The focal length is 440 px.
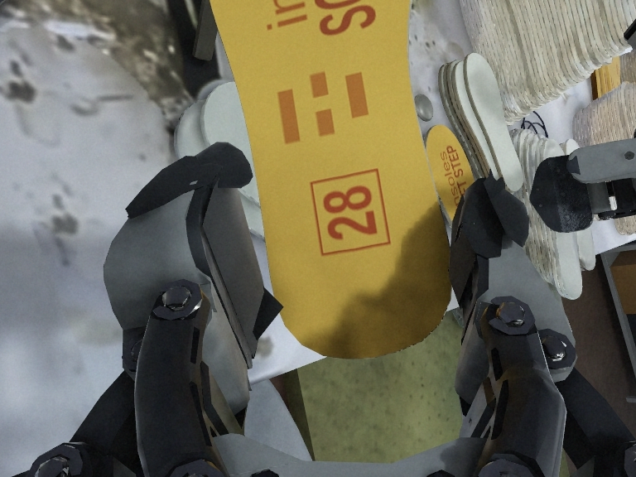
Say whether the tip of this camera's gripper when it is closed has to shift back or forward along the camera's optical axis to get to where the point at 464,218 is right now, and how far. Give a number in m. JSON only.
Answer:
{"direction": "back", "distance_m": 0.021}

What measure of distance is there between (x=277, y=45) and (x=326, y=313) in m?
0.088

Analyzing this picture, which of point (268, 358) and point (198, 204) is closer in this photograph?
point (198, 204)

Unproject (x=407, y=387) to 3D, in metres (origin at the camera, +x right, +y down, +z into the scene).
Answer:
(0.289, 0.476, 1.403)

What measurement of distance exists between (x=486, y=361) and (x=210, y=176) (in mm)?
69

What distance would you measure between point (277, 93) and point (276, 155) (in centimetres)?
2.0

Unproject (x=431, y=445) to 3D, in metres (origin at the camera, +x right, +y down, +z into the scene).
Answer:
(0.375, 0.682, 1.435)

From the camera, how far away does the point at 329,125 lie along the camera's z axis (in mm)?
140

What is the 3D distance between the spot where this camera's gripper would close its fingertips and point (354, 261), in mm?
20

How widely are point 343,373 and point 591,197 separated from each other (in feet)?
3.358

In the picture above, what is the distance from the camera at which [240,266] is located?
113 mm

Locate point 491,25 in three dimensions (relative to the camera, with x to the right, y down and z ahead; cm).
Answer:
(19.5, -23.9, 48.6)

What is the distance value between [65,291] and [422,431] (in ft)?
4.644

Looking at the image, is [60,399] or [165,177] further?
[60,399]

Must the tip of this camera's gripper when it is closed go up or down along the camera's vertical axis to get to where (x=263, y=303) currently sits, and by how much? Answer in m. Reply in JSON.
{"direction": "down", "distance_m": 0.032}

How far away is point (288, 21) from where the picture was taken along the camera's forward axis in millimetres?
145

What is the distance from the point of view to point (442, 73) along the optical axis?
45.3cm

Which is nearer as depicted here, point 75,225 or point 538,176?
point 75,225

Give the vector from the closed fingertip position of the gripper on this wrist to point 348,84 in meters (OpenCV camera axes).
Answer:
(-0.002, -0.036, 0.007)

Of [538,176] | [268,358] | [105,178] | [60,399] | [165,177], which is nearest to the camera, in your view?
[165,177]

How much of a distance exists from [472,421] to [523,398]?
0.97 inches

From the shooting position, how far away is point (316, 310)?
137mm

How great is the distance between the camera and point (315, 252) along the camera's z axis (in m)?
0.138

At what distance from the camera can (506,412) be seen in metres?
0.064

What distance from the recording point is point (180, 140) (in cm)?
26.5

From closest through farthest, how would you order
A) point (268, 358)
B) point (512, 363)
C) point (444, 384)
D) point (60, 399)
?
point (512, 363), point (60, 399), point (268, 358), point (444, 384)

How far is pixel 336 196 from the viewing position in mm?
137
